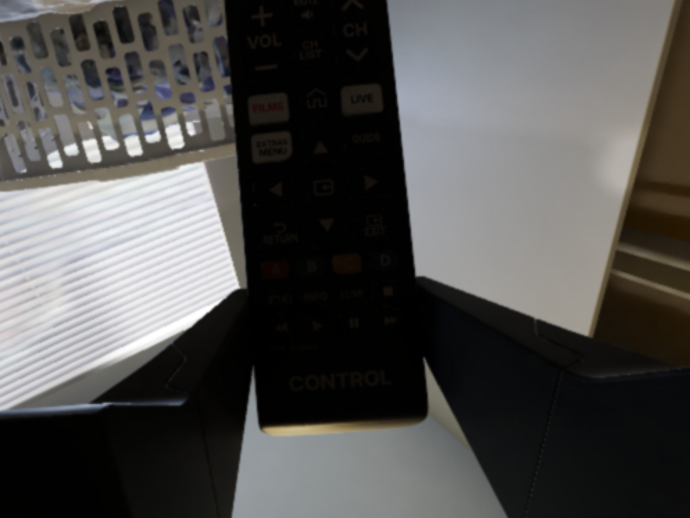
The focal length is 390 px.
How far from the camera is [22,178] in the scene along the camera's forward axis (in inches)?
20.60

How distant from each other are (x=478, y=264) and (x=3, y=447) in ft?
4.764

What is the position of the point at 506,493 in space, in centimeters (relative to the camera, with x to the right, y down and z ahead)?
(2.8, 4.3, 8.0)

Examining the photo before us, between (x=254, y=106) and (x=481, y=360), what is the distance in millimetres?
77

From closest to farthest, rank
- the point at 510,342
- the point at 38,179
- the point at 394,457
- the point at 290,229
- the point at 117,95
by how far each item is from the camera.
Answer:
the point at 510,342 < the point at 290,229 < the point at 38,179 < the point at 117,95 < the point at 394,457

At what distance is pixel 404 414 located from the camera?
0.102 metres

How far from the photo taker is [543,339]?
0.238 ft

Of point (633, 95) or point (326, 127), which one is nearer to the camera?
point (326, 127)

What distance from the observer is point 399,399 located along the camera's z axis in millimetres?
101

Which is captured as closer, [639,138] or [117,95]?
[117,95]

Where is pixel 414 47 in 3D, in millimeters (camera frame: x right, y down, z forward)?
(195, -652, 1236)

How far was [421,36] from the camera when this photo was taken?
47.33 inches

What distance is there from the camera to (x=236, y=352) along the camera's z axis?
7.9 centimetres

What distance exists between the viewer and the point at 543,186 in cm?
113.0

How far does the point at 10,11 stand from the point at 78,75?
0.476ft

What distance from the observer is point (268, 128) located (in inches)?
3.81

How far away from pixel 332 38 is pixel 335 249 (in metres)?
0.054
